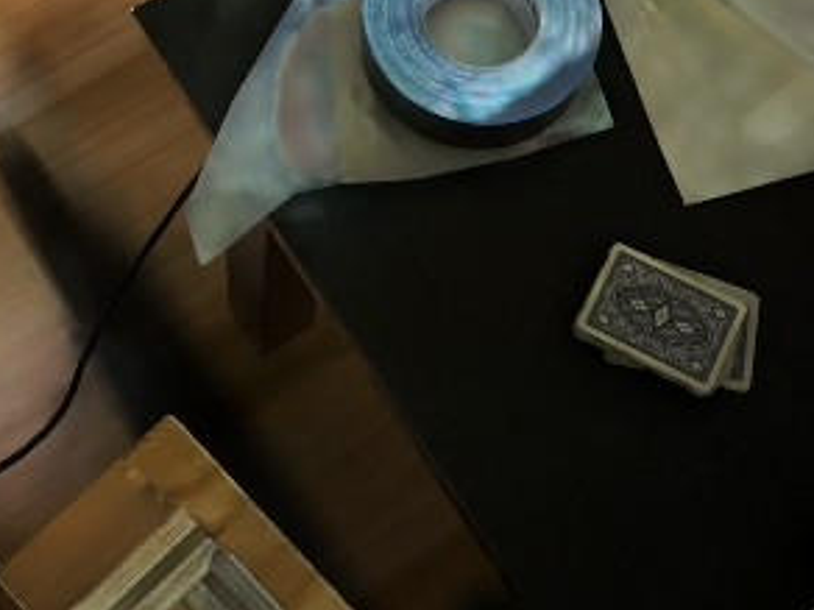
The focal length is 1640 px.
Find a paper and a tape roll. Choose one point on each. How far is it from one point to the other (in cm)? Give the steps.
Paper: at (768, 15), depth ≈ 110.4 cm
Tape roll: at (391, 4), depth ≈ 106.3 cm
Gap across the image ≈ 25.8 cm
Depth gap = 110.4 - 106.3 = 4.1 cm
Total distance = sqrt(gap across the image^2 + depth gap^2) = sqrt(25.8^2 + 4.1^2) = 26.1 cm
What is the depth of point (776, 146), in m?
1.073
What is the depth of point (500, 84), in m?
1.042
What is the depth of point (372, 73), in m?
1.073
